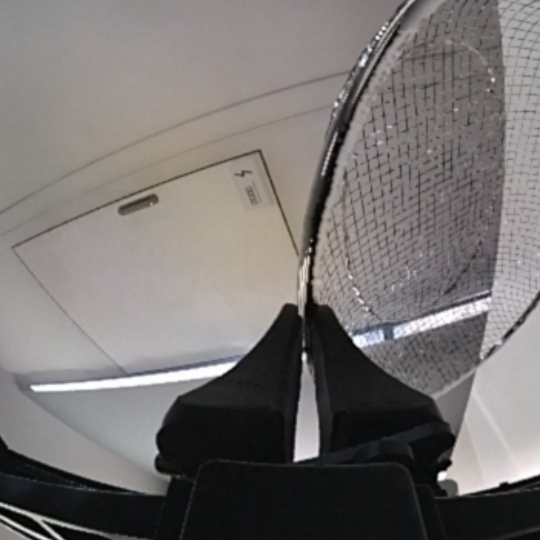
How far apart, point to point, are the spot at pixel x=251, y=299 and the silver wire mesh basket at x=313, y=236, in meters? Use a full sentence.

A straight line from the spot at pixel x=251, y=299 to the silver wire mesh basket at x=313, y=236 would be 1.073m long.

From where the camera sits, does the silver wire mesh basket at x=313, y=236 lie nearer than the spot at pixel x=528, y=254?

yes

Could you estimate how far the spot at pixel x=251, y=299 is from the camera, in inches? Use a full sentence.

The spot at pixel x=251, y=299 appears at a camera distance of 45.4in.

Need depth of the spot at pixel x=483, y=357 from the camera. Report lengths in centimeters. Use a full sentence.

The distance between the lens and the spot at pixel x=483, y=357 is 26.3cm.

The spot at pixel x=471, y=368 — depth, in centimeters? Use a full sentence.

Looking through the camera, the spot at pixel x=471, y=368 is about 26.4cm away.

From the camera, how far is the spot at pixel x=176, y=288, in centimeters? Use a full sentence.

Looking through the camera, the spot at pixel x=176, y=288 is about 112.6cm away.

